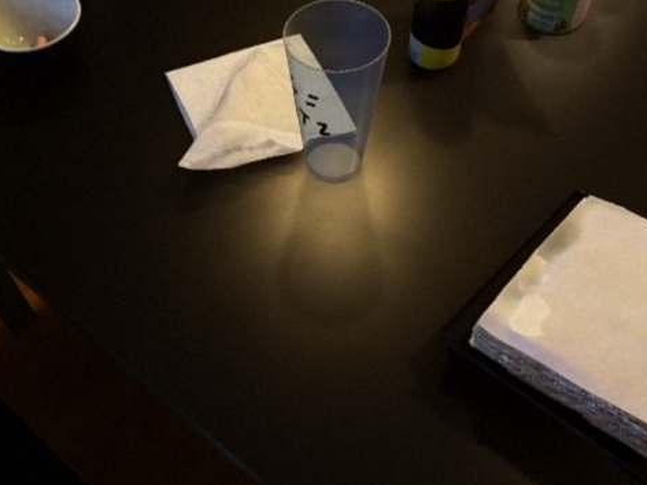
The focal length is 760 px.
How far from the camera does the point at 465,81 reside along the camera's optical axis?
875mm

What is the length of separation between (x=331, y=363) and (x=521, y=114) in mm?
366

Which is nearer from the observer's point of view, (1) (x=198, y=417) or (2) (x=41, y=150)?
(1) (x=198, y=417)

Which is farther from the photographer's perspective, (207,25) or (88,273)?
(207,25)

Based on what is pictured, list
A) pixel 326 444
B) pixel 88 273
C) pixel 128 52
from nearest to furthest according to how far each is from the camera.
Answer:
pixel 326 444
pixel 88 273
pixel 128 52

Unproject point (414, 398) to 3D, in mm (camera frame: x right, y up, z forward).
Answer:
(79, -135, 662)

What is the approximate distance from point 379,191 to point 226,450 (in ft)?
1.005

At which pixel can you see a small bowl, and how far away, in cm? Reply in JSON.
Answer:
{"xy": [8, 41], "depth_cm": 88.0}

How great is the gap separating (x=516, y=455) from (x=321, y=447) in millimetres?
161

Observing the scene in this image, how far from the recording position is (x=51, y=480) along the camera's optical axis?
0.903 m

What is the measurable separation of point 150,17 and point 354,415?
0.564 meters

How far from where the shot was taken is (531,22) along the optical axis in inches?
36.09

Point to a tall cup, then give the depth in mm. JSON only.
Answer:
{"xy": [326, 85], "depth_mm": 655}

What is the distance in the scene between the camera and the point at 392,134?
2.725 feet

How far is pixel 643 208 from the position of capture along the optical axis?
77.6 centimetres

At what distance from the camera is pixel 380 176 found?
2.622 ft

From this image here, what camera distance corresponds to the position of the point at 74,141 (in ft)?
2.706

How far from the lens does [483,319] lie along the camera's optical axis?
61.7 cm

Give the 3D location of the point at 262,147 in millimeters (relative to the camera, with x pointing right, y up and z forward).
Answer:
(-63, 98, 789)
